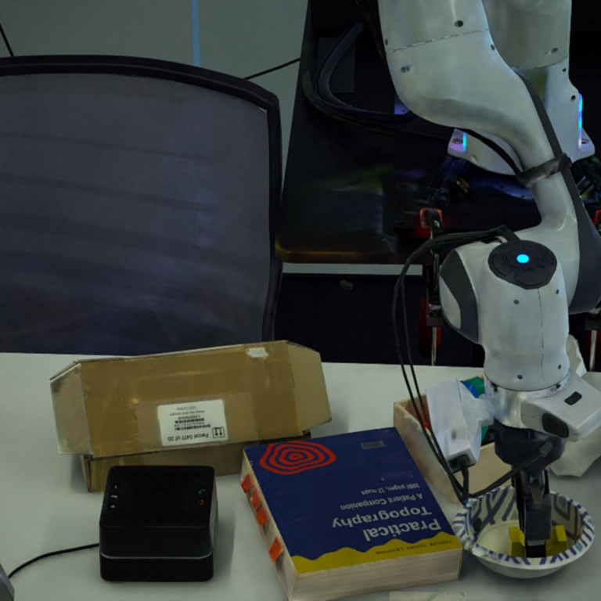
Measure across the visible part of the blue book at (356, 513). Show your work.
True span ≈ 19.8 cm
Edges: (258, 528), (436, 501)
Apparent span = √((436 − 258)² + (528 − 501)²) = 180 px
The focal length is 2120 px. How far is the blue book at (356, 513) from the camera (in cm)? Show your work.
Depth = focal length × true span ÷ apparent span = 2120 × 19.8 ÷ 180 = 233.2 cm
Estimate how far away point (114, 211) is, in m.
2.853
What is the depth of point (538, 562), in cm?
222.5
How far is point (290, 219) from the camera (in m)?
2.672
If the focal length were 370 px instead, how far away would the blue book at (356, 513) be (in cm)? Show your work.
Depth = focal length × true span ÷ apparent span = 370 × 19.8 ÷ 180 = 40.7 cm
